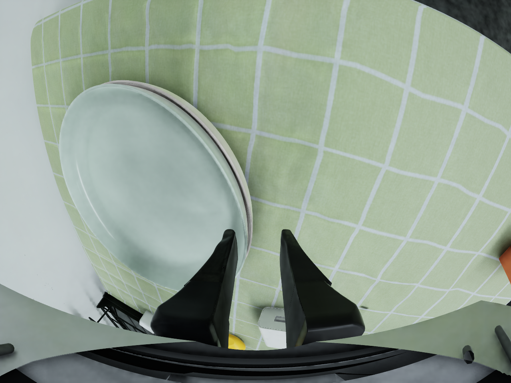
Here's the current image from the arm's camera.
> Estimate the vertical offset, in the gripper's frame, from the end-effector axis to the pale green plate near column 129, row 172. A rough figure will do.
2 cm up.
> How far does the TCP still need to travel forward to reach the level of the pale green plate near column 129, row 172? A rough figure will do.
5 cm.
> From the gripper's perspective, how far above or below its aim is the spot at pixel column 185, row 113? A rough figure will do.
7 cm up.
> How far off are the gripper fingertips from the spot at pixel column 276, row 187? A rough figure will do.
4 cm.
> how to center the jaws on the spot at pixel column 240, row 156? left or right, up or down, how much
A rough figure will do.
1 cm to the left; 3 cm up.
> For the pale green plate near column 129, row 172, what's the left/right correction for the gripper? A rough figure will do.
10 cm to the left.
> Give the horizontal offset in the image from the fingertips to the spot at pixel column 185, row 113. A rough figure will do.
4 cm to the left.
